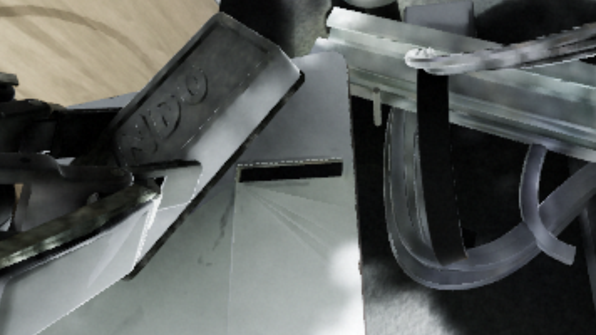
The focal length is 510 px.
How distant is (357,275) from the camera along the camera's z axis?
24.1 cm

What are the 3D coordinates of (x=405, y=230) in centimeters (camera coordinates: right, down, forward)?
(6.3, 3.4, 28.5)

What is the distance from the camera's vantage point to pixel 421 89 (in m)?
0.243

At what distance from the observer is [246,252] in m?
0.267

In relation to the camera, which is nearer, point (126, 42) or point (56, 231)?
point (56, 231)

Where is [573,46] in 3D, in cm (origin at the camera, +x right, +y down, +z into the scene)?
(11.7, -5.1, 19.4)

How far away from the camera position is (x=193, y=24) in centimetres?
107.9

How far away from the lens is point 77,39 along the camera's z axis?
0.774 meters

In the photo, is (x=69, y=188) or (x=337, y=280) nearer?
(x=69, y=188)

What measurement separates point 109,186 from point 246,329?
0.098 metres

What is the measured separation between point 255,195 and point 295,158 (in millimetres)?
28

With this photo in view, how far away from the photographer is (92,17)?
0.802 meters

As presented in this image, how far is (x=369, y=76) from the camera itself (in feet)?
0.968

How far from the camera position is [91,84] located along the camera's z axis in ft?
2.629

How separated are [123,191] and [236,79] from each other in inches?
3.16

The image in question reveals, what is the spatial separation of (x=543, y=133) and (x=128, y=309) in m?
0.240
